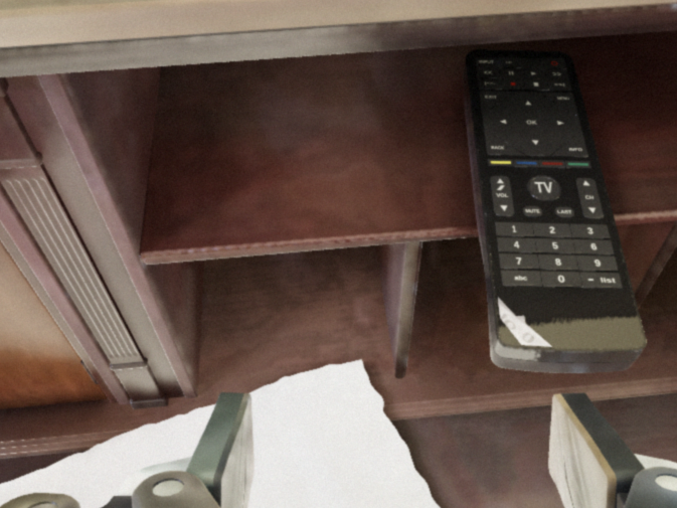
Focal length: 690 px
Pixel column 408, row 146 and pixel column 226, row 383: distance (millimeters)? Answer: 173
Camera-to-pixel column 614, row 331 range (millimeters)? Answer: 227
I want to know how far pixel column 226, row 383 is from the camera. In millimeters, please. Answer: 391
